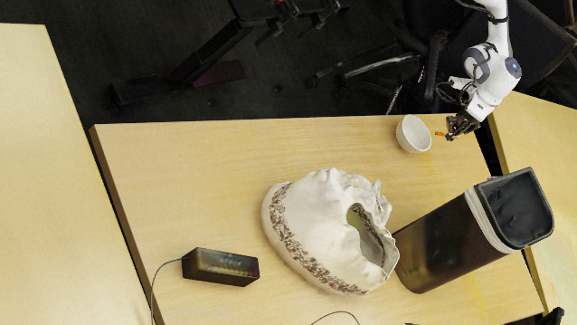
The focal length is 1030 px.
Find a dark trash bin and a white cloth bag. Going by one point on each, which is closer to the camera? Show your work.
Dark trash bin: pixel (421, 260), depth ≈ 300.6 cm
White cloth bag: pixel (307, 231), depth ≈ 268.5 cm
Comparison: 268.5 < 300.6
Closer to the camera: white cloth bag
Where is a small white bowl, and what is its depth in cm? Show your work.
Location: (409, 131)
Opposite edges: (399, 121), (427, 149)
Apparent size = sqrt((427 - 399)^2 + (149 - 121)^2) = 40 px
Physical size ≈ 13.1 cm
Depth = focal length * physical size / apparent size = 1030 * 13.1 / 40 = 337.3 cm
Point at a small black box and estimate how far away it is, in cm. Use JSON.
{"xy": [202, 258], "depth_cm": 248.1}
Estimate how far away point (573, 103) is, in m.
4.824
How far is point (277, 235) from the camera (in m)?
2.716
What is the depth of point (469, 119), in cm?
316.4
